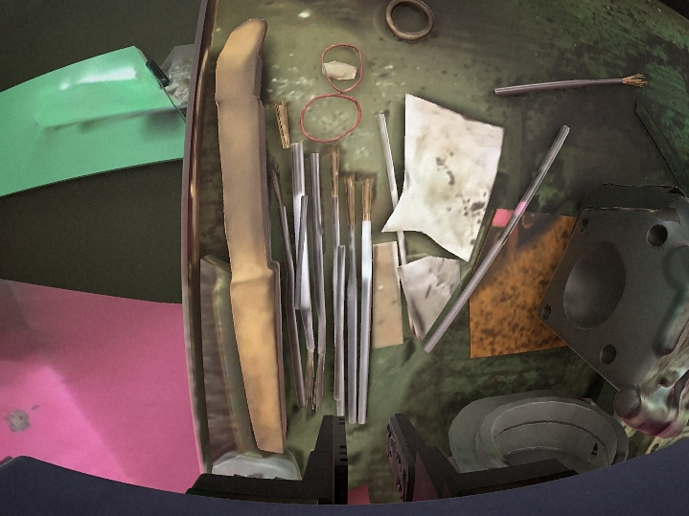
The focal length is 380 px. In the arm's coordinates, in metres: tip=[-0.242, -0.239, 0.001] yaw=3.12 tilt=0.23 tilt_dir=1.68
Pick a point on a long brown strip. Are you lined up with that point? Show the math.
Long brown strip: pixel (254, 384)
Spot straight below the gripper: (347, 335)
Offset right in the image ≈ -0.051 m
Offset up in the image ≈ -0.016 m
Image right, in the arm's axes = (cos(yaw), sin(yaw)) = (cos(3.12), sin(3.12)) = (-1.000, 0.022)
Image up, in the arm's axes = (-sin(yaw), cos(yaw)) = (-0.022, -1.000)
Move = offset right × image right + offset up × image up = -0.051 × (-1.000, 0.022) + (-0.016) × (-0.022, -1.000) = (0.051, 0.015) m
Goal = tip + move = (-0.242, -0.239) + (0.051, 0.015) = (-0.191, -0.224) m
Distance to move = √(0.051² + 0.015²) = 0.053 m
Lined up (within 0.02 m)? 0.053 ≥ 0.02, so no
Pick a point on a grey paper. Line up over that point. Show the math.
Grey paper: pixel (436, 281)
Spot straight below the gripper: (347, 335)
Offset right in the image ≈ 0.049 m
Offset up in the image ≈ 0.032 m
Image right, in the arm's axes = (cos(yaw), sin(yaw)) = (cos(3.12), sin(3.12)) = (-1.000, 0.022)
Image up, in the arm's axes = (-sin(yaw), cos(yaw)) = (-0.022, -1.000)
Move = offset right × image right + offset up × image up = 0.049 × (-1.000, 0.022) + 0.032 × (-0.022, -1.000) = (-0.050, -0.031) m
Goal = tip + move = (-0.242, -0.239) + (-0.050, -0.031) = (-0.292, -0.270) m
Distance to move = √((-0.050)² + (-0.031)²) = 0.059 m
Lined up to begin with (within 0.02 m)? 0.059 ≥ 0.02, so no
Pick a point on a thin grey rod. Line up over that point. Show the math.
Thin grey rod: pixel (385, 143)
Spot straight below the gripper: (347, 335)
Offset right in the image ≈ 0.019 m
Offset up in the image ≈ 0.107 m
Image right, in the arm's axes = (cos(yaw), sin(yaw)) = (cos(3.12), sin(3.12)) = (-1.000, 0.022)
Image up, in the arm's axes = (-sin(yaw), cos(yaw)) = (-0.022, -1.000)
Move = offset right × image right + offset up × image up = 0.019 × (-1.000, 0.022) + 0.107 × (-0.022, -1.000) = (-0.021, -0.107) m
Goal = tip + move = (-0.242, -0.239) + (-0.021, -0.107) = (-0.263, -0.346) m
Distance to move = √((-0.021)² + (-0.107)²) = 0.109 m
Lined up to begin with (within 0.02 m)? 0.109 ≥ 0.02, so no
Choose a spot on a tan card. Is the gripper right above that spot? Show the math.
Tan card: pixel (389, 308)
Spot straight below the gripper: (347, 335)
Offset right in the image ≈ 0.023 m
Offset up in the image ≈ 0.016 m
Image right, in the arm's axes = (cos(yaw), sin(yaw)) = (cos(3.12), sin(3.12)) = (-1.000, 0.022)
Image up, in the arm's axes = (-sin(yaw), cos(yaw)) = (-0.022, -1.000)
Move = offset right × image right + offset up × image up = 0.023 × (-1.000, 0.022) + 0.016 × (-0.022, -1.000) = (-0.023, -0.015) m
Goal = tip + move = (-0.242, -0.239) + (-0.023, -0.015) = (-0.265, -0.254) m
Distance to move = √((-0.023)² + (-0.015)²) = 0.027 m
Lined up (within 0.02 m)? 0.027 ≥ 0.02, so no
